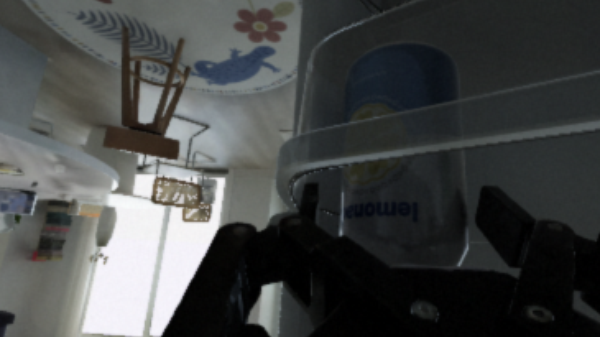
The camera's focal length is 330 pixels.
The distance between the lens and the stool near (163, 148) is 1808 millimetres.
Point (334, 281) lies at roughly 96 millimetres from the camera.
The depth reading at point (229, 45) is 1972 millimetres.
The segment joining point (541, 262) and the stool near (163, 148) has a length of 1894 millimetres.
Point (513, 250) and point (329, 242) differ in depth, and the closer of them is point (329, 242).
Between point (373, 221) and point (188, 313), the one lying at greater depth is point (373, 221).
